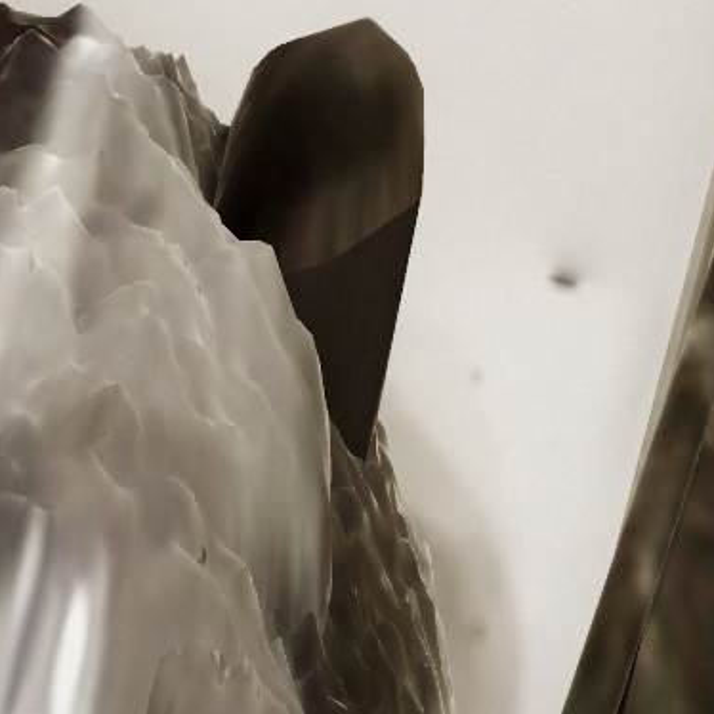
the spot at pixel (277, 625) z distance from camera:
43cm.
the spot at pixel (142, 308) distance from viewpoint:
42cm.
camera-to-spot at pixel (371, 170) distance:
45cm.
the spot at pixel (115, 210) distance from viewpoint:
43cm.
the spot at pixel (312, 161) depth value:
45cm.
depth reading for the spot at pixel (140, 489):
41cm.
distance between the spot at pixel (371, 170) and the spot at pixel (312, 161):
1cm.
the spot at pixel (170, 665) camera distance:
41cm.
